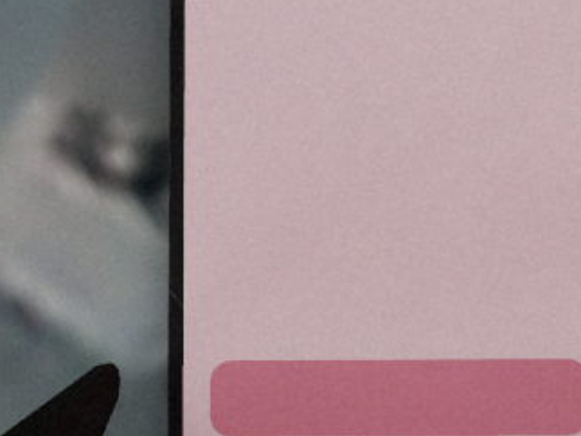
I'd like the distance from the camera to the point at (225,15).
[A] 2.2cm
[B] 3.8cm
[C] 11.0cm
[D] 6.5cm
C
Estimate how far the point at (225,15) lies from the point at (569,186) in the physical scene.
[A] 7.2cm
[B] 15.5cm
A
How far away does the point at (99,38) sit from the point where this was shot?
[A] 33.5cm
[B] 20.3cm
[C] 7.5cm
[D] 12.3cm
D
